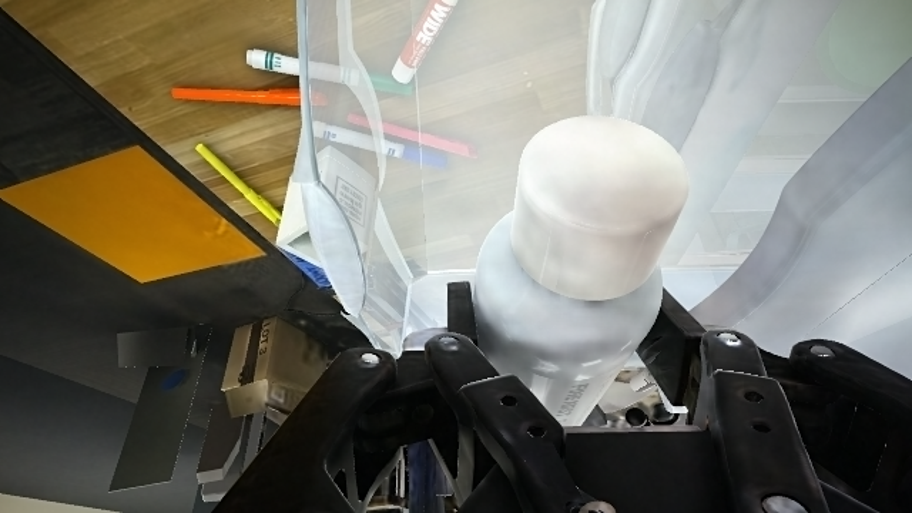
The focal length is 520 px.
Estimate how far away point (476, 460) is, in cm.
10.0
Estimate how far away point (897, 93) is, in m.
0.122
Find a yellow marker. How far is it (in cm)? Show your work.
Location: (215, 163)
Endpoints: (197, 145), (249, 193)
Span in the image = sqrt((249 - 197)^2 + (193 - 145)^2) = 71 px
Actual span: about 7.5 cm
Depth = focal length * actual span / span in the image = 520 * 7.5 / 71 = 54.9 cm
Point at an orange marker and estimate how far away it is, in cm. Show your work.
Location: (193, 96)
Endpoints: (172, 93), (256, 96)
Span in the image = sqrt((256 - 172)^2 + (96 - 93)^2) = 84 px
Actual span: about 7.4 cm
Depth = focal length * actual span / span in the image = 520 * 7.4 / 84 = 45.8 cm
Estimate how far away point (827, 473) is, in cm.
11.5
